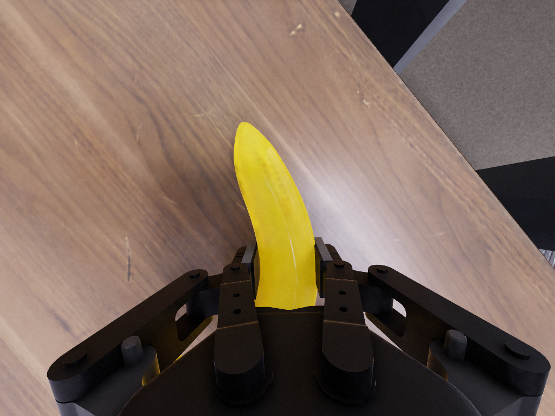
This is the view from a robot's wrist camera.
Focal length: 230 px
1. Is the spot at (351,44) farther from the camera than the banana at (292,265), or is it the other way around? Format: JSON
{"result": "spot at (351,44)"}
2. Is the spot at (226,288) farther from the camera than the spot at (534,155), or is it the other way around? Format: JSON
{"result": "spot at (534,155)"}
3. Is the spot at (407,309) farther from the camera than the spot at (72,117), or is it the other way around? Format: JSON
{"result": "spot at (72,117)"}
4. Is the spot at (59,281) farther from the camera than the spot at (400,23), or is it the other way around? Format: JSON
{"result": "spot at (400,23)"}
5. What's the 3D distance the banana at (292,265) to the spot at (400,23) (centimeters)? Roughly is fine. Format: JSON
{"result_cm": 50}
